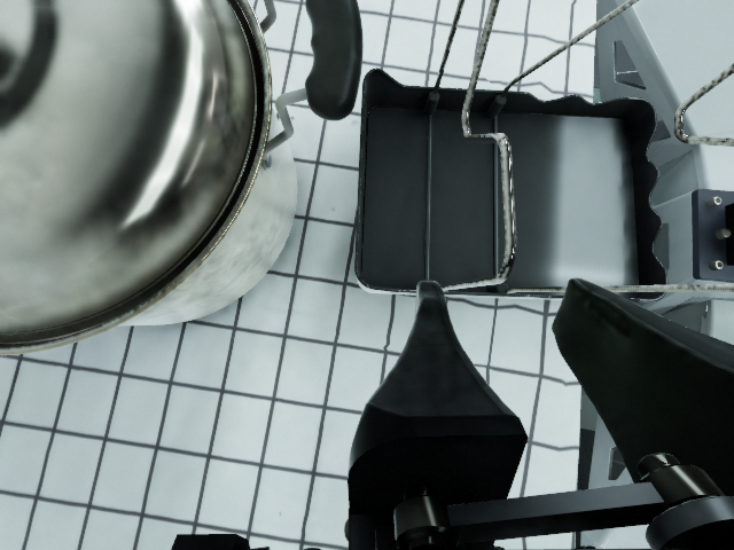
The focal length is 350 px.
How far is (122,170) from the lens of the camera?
4.94 inches

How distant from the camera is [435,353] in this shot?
0.241ft

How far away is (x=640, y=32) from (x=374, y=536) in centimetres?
45.7

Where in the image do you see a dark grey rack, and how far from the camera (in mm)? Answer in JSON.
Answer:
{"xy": [492, 173], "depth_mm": 250}

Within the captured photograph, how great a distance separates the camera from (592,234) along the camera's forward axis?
24.6cm

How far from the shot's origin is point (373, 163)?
249mm

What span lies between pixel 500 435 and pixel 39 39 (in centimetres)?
18.1

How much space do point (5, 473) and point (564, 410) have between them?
16.45 inches

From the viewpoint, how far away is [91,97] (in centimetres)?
12.3

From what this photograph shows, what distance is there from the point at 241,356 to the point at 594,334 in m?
0.238

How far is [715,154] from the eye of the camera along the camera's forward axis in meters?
0.359

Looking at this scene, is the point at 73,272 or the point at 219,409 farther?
the point at 219,409

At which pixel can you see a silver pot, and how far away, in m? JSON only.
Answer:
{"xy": [262, 198], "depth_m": 0.198}

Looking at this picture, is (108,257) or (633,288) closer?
(108,257)

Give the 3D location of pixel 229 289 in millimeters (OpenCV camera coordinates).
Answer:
(-91, 9, 234)

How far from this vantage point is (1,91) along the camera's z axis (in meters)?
0.117

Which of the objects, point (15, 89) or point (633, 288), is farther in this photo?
point (633, 288)

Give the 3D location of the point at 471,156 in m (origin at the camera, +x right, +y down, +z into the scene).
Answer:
(0.075, -0.084, 0.251)

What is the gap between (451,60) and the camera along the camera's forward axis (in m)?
0.303
